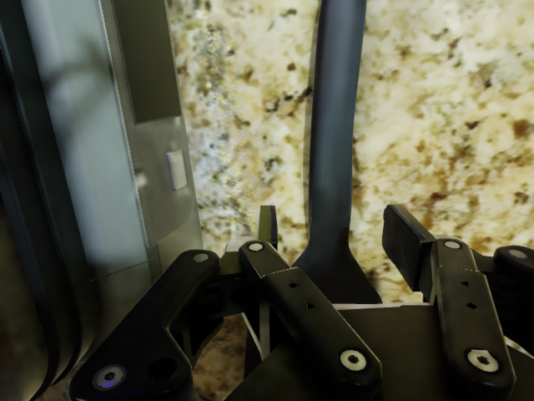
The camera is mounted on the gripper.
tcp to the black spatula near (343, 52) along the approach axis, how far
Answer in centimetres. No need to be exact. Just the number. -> 4
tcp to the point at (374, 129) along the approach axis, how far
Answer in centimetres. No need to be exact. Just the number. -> 5
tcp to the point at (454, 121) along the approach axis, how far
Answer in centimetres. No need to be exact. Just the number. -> 5
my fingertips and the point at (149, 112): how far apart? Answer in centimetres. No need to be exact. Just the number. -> 10
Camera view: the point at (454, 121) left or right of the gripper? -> right
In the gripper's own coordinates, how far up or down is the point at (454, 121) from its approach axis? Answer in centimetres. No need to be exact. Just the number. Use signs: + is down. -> -4
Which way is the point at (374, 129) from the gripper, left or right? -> right
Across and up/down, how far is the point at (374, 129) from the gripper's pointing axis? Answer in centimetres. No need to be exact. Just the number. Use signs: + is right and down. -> 3, -3
